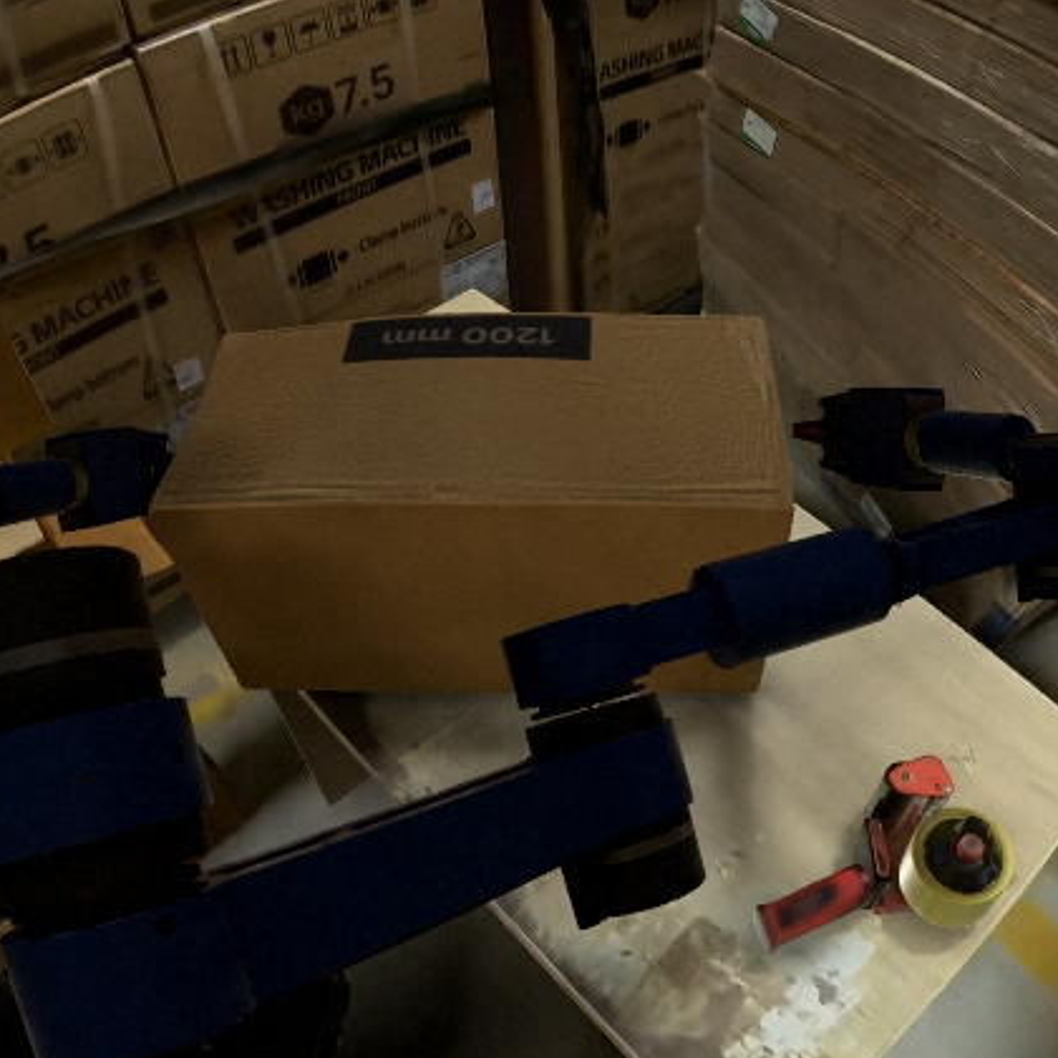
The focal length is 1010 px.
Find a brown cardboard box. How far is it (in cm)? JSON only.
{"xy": [484, 530], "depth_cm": 83.1}
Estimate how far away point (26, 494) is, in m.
0.71
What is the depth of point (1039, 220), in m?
1.12
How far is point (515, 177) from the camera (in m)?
1.93
